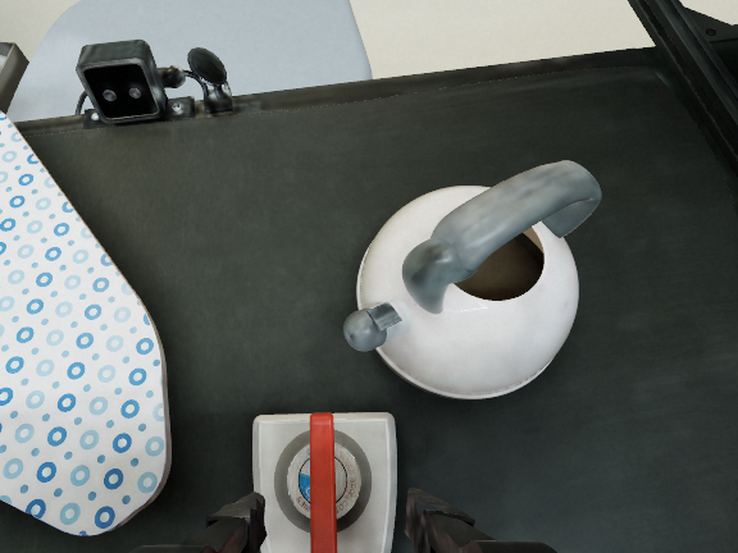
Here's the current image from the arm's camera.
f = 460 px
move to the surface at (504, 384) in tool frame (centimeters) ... 8.8 right, 3.6 up and 5.5 forward
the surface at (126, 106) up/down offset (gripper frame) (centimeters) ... 21.5 up
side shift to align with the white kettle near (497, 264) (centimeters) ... 10.6 right
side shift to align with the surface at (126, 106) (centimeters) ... 14.7 left
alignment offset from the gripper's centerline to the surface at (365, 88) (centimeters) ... 2.7 right and 24.1 up
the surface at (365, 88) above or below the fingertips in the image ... above
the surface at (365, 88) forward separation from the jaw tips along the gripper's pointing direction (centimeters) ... 17.4
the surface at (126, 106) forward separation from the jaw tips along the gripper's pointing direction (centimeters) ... 14.2
